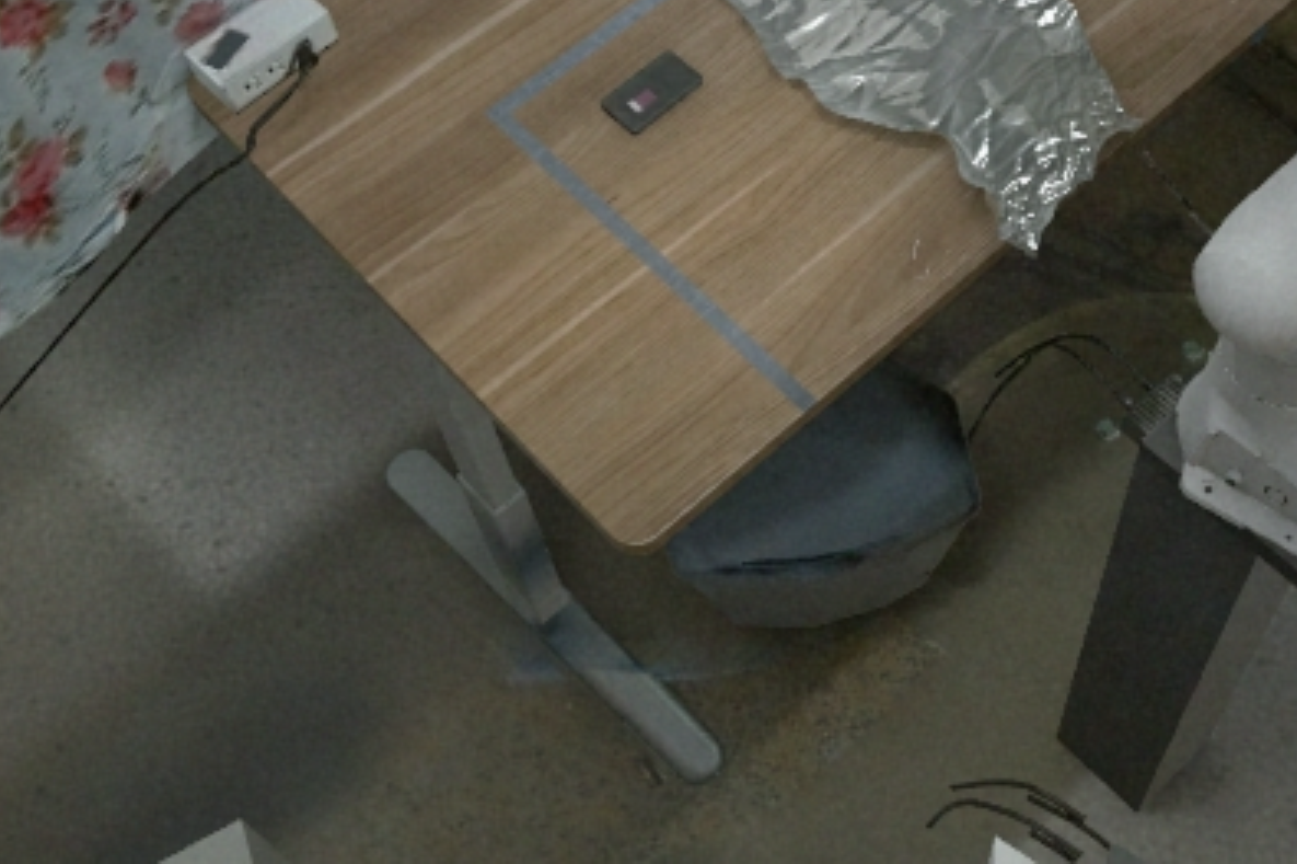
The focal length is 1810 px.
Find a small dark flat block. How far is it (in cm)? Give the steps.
Position in the image: (648, 90)
Opposite edges: (615, 121), (689, 63)
Apparent span = sqrt((689 - 615)^2 + (121 - 63)^2) = 94 px
Physical span: about 10.0 cm
Depth = focal length * physical span / apparent span = 1810 * 10.0 / 94 = 192.6 cm
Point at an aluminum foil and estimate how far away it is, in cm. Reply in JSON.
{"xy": [980, 100], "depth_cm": 178.8}
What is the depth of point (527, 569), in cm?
233.3
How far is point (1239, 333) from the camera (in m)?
1.27
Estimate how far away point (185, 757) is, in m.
2.46
